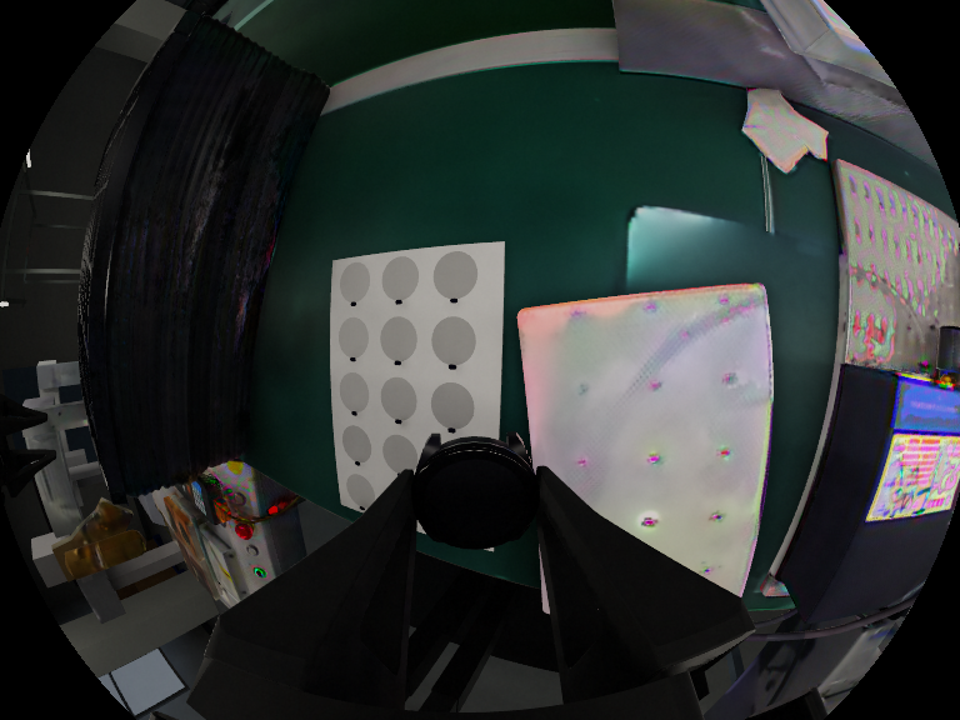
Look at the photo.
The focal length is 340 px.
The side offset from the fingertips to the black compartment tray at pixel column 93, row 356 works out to 0.31 meters to the left.
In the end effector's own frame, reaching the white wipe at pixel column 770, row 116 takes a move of 0.21 meters to the right, 0.18 meters up and 0.11 meters forward.
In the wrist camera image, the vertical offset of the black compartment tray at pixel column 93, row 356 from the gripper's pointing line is 0.02 meters up.
